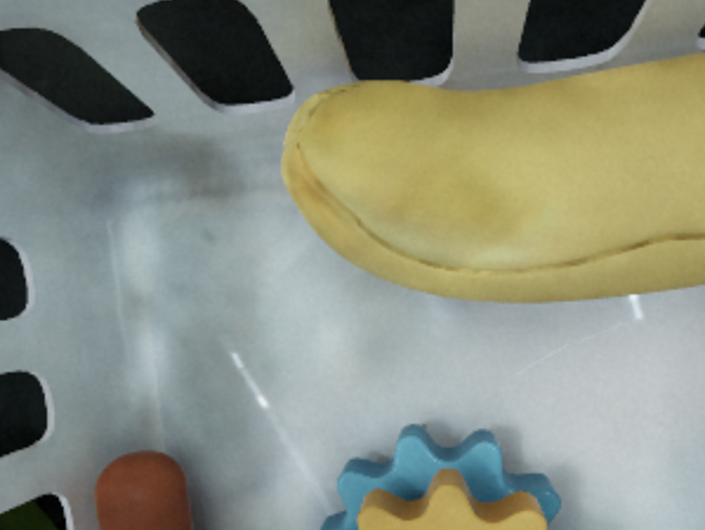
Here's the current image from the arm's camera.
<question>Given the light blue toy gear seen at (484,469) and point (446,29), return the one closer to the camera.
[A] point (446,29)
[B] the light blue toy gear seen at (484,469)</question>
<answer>[B] the light blue toy gear seen at (484,469)</answer>
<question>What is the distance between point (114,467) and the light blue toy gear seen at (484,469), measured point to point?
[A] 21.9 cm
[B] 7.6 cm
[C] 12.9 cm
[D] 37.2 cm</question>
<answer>[B] 7.6 cm</answer>
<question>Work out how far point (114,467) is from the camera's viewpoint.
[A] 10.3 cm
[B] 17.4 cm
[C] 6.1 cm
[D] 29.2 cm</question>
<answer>[A] 10.3 cm</answer>
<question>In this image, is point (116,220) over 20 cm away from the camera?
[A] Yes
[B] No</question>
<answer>[B] No</answer>
